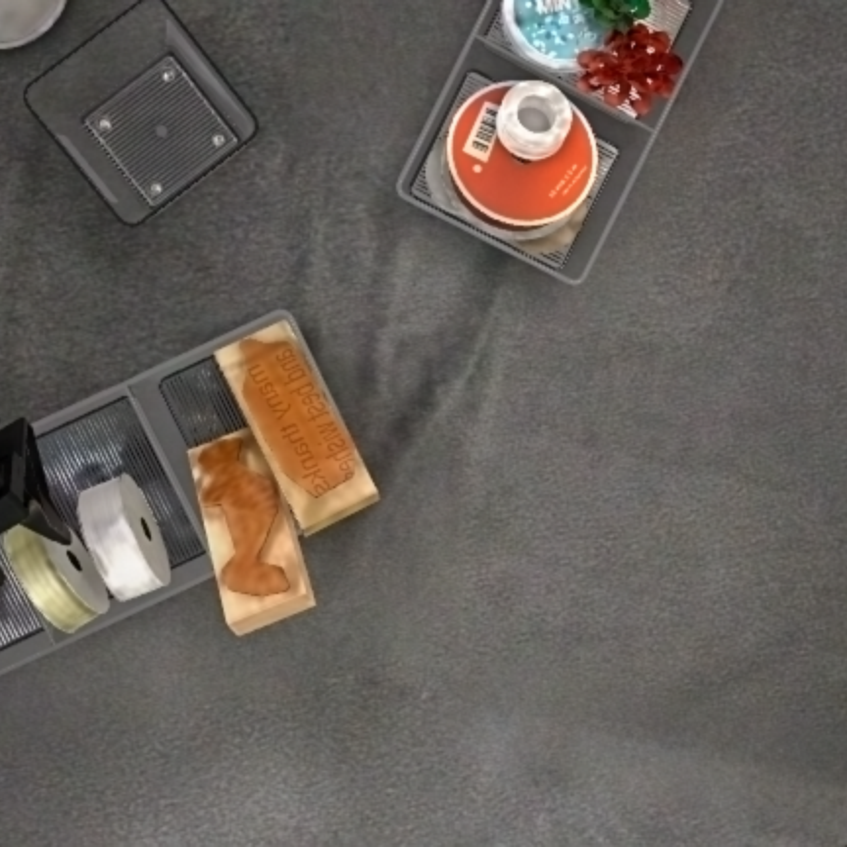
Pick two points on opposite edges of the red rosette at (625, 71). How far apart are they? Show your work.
Actual size: about 5.4 cm
Edge pixels: (610, 105), (646, 25)
Size in the image = sqrt((646 - 610)^2 + (105 - 25)^2) = 88 px
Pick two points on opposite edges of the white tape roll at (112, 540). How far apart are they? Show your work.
Actual size: about 7.3 cm
Edge pixels: (102, 484), (144, 593)
Size in the image = sqrt((144 - 102)^2 + (593 - 484)^2) = 117 px
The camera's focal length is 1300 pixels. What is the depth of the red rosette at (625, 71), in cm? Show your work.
Distance = focal length * actual size / size in the image = 1300 * 5.4 / 88 = 79.8 cm
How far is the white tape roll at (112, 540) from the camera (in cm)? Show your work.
Distance = focal length * actual size / size in the image = 1300 * 7.3 / 117 = 81.1 cm
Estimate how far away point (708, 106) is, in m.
0.886
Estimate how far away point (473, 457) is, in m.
0.885
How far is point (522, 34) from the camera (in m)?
0.825
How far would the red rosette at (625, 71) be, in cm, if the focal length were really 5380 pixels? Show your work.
Distance = focal length * actual size / size in the image = 5380 * 5.4 / 88 = 330.1 cm
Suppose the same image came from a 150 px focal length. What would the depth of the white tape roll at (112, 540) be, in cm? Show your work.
Distance = focal length * actual size / size in the image = 150 * 7.3 / 117 = 9.4 cm
